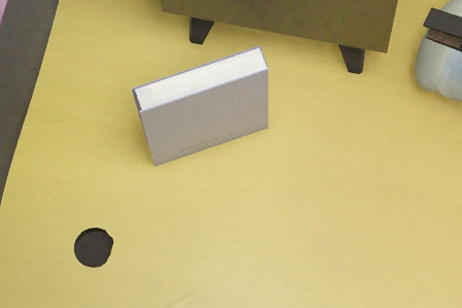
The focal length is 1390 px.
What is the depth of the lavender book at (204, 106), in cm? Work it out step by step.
Physical size: about 17.2 cm
Endpoints: (142, 127), (268, 85)
Size in pixels = sqrt((268 - 142)^2 + (127 - 85)^2) = 133 px
Distance from the camera = focal length * physical size / size in pixels = 1390 * 17.2 / 133 = 179.8 cm
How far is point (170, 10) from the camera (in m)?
1.91
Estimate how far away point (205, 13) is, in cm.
189.3
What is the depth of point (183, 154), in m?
1.96
